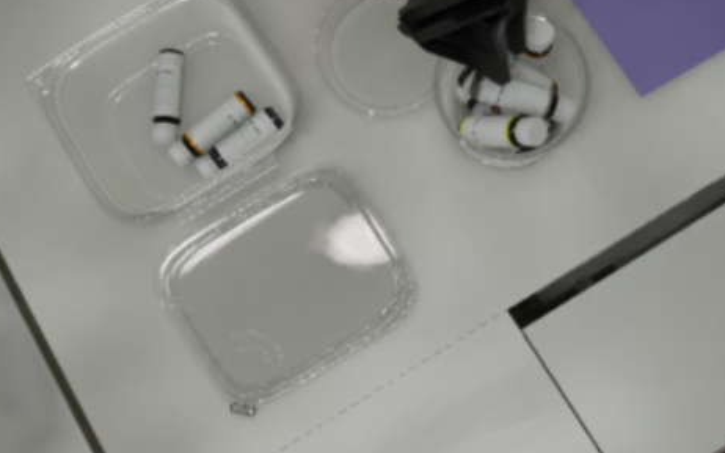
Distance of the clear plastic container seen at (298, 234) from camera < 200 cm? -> Yep.
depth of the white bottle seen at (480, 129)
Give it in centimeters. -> 76.9 cm.
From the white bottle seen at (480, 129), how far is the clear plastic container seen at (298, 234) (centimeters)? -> 16.3 cm.
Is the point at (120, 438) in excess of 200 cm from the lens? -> Nope.
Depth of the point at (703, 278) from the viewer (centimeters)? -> 77.3 cm.
